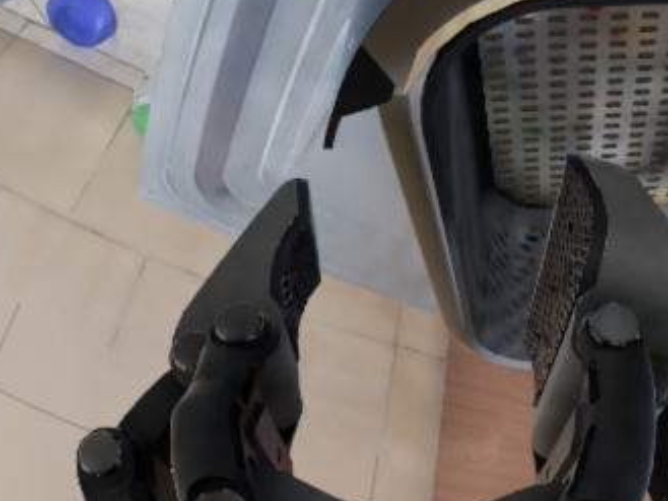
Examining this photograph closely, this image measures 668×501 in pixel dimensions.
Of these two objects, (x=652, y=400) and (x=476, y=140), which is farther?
(x=476, y=140)

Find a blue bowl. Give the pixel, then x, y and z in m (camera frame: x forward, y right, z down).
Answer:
[88,7], at (1.243, -0.649, -0.587)

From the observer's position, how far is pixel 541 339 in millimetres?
120

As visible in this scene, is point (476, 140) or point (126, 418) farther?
point (476, 140)

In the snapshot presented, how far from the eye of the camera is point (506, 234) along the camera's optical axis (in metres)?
0.32

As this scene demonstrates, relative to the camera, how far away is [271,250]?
108mm

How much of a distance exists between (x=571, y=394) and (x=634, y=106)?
0.704 ft

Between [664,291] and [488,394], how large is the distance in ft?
4.72

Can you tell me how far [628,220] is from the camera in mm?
80

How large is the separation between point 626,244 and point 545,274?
0.03 m

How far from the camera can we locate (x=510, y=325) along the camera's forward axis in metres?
0.29

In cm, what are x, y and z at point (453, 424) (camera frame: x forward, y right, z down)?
(134.3, 28.7, 44.5)

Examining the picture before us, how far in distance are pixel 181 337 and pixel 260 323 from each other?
1.8cm

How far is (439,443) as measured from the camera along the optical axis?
130.6cm

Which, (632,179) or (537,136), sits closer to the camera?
(632,179)

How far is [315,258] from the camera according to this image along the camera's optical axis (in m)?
0.12

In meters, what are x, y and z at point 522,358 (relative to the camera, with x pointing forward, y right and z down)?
(0.281, 0.098, 0.059)

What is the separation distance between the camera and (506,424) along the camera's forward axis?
1393mm
